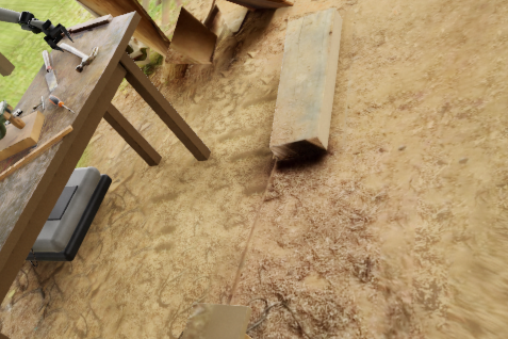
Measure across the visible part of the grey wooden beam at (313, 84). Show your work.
Physical size ≈ 26.5 cm
Edges: (280, 80), (334, 87)
Apparent size = √((334 - 280)² + (87 - 80)²) = 54 px
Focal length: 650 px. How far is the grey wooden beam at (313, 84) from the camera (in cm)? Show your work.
Distance from the camera = focal length · physical size / apparent size = 650 · 26.5 / 54 = 319.0 cm
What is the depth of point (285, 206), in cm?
265.8
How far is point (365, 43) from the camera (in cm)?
307.9
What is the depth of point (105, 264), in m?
3.032
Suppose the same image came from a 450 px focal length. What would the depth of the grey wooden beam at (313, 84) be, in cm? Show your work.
Distance from the camera = focal length · physical size / apparent size = 450 · 26.5 / 54 = 220.8 cm
